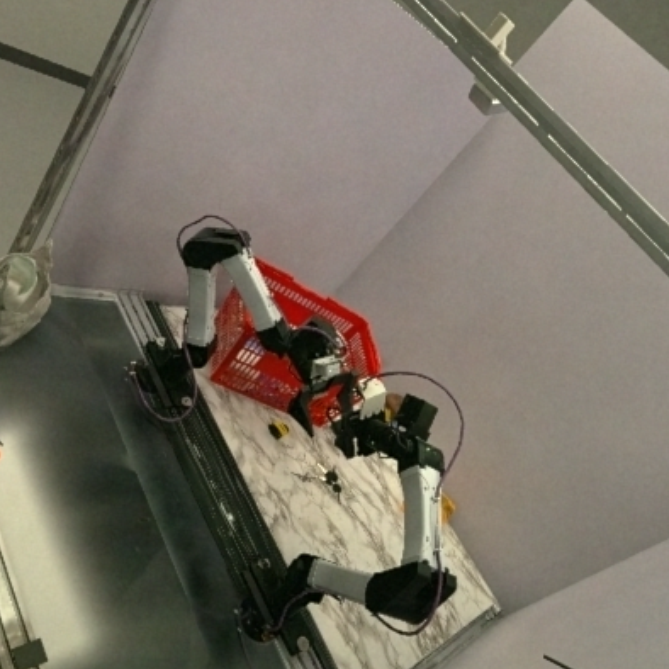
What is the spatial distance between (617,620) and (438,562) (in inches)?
12.63

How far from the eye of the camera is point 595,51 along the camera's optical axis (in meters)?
1.665

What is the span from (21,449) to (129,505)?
0.231 metres

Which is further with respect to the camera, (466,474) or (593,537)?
(466,474)

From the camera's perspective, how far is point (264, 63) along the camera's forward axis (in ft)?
4.239

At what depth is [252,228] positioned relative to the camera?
5.469 feet

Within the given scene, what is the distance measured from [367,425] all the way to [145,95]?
2.616ft

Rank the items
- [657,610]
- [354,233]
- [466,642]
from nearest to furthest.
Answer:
[657,610] → [466,642] → [354,233]

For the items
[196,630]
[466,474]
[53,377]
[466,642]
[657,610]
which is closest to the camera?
[657,610]

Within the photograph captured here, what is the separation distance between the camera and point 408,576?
896 millimetres

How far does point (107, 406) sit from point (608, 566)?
134.5 cm

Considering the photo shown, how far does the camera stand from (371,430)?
3.846 feet

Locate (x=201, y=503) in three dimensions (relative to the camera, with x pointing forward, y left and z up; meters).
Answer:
(1.265, 0.293, -0.372)

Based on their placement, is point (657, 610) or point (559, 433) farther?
point (559, 433)

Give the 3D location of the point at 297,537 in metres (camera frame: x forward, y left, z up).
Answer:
(1.383, 0.088, -0.487)

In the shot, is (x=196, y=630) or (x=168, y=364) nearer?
(x=196, y=630)

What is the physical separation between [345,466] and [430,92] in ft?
3.430

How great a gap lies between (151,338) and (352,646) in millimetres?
891

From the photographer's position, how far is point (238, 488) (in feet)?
4.473

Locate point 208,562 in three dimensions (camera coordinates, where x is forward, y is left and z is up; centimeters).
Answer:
(117.4, 26.0, -46.9)

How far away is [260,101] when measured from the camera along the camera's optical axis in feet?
4.456

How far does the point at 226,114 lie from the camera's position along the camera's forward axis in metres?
1.337

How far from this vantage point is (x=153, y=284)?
63.44 inches
